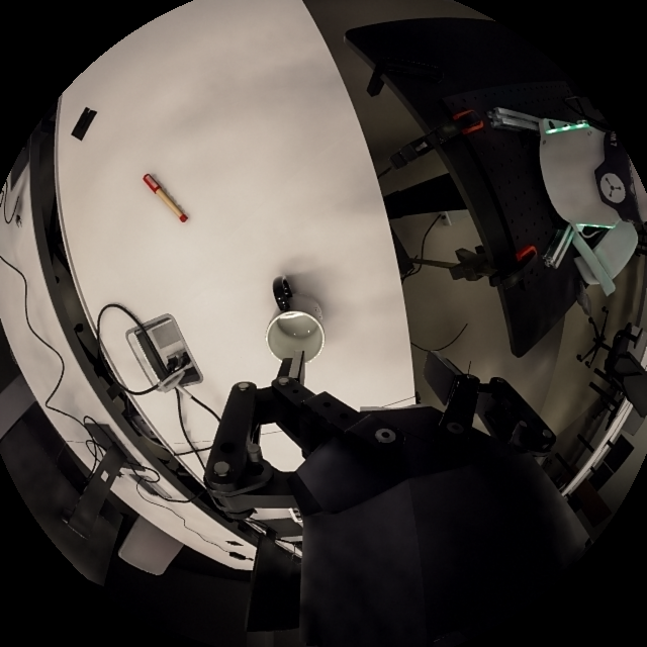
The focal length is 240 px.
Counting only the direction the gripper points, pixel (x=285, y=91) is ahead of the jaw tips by 22.1cm.
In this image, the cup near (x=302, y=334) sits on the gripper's left.
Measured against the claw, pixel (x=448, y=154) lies right.
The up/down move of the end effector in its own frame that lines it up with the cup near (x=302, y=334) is 7.3cm down.
